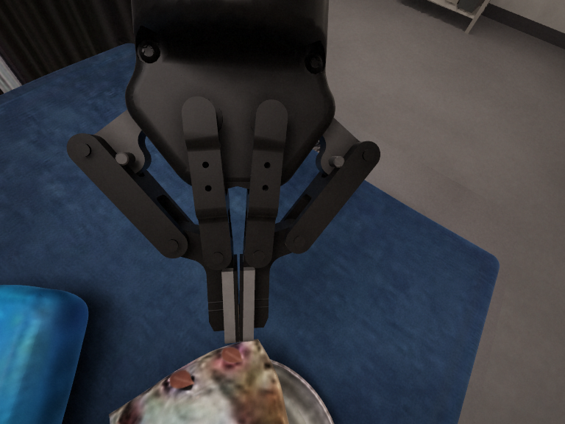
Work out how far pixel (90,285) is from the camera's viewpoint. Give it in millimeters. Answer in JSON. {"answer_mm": 242}
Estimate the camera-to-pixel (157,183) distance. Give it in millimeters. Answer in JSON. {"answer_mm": 130}
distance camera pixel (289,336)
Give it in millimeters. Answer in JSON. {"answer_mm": 241}
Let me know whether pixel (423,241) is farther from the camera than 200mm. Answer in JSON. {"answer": true}
